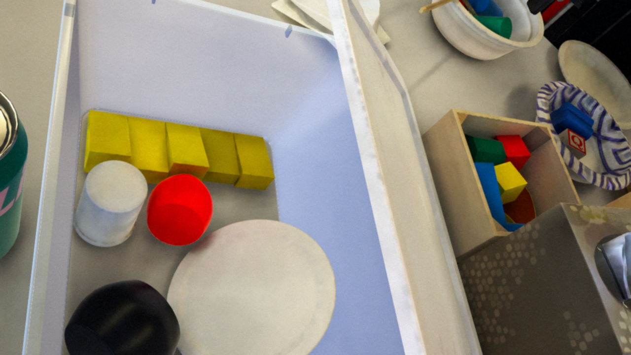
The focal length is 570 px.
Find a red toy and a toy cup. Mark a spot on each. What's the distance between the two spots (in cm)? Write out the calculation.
Red toy: at (182, 194), depth ~ 37.8 cm
Toy cup: at (102, 205), depth ~ 34.4 cm
Offset in the image plane ~ 4.1 cm
Depth offset = 37.8 - 34.4 = 3.4 cm
Distance = sqrt(offset in the image plane**2 + depth offset**2) = sqrt(4.1**2 + 3.4**2) = 5.3 cm
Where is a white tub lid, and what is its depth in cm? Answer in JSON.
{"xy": [382, 140], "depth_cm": 40.9}
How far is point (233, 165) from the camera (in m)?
0.446
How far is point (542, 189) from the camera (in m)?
0.589
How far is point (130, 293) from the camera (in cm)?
32.0
